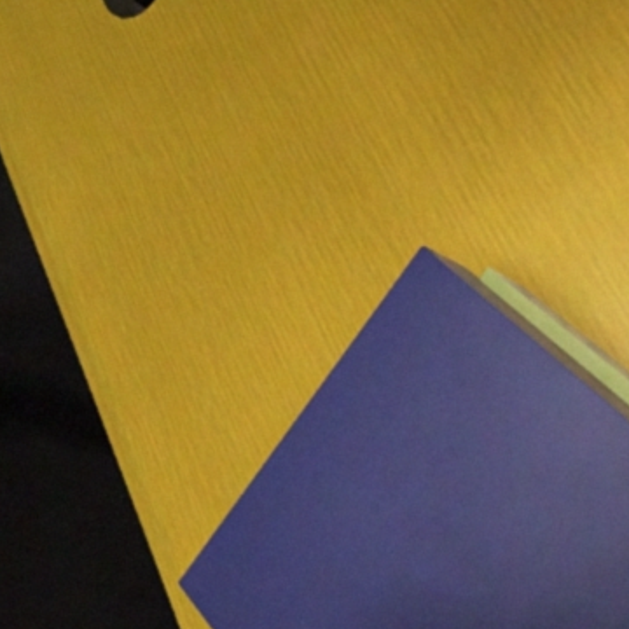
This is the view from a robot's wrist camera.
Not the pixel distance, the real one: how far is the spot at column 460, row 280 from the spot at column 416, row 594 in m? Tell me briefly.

Roughly 0.097 m in a straight line.

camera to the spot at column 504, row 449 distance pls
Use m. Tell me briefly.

Its depth is about 0.202 m.

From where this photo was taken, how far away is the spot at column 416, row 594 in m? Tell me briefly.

About 0.210 m.

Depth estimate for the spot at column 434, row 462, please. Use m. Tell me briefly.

I'd estimate 0.214 m.

